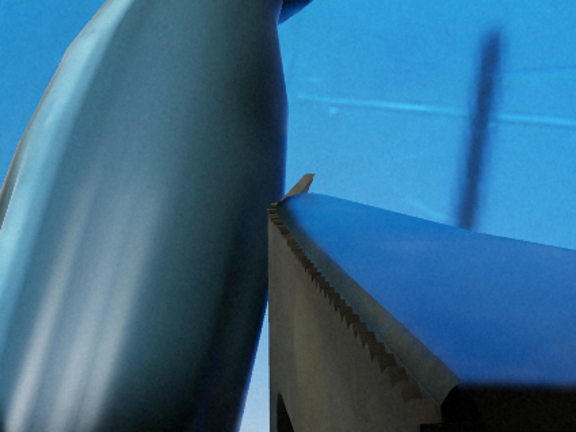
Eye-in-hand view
> Could you estimate how far pixel <396, 187> is from the camera (cm)? No need to be exact.
The camera is 27 centimeters from pixel <396, 187>.
> Determine whether pixel <225, 385> or pixel <77, 8> is closer to the camera.
That's pixel <225, 385>.
> Tell me by how much pixel <563, 77> is farther from the camera than pixel <23, 402>. In cm, please. No need to be exact.
Roughly 21 centimeters farther from the camera.
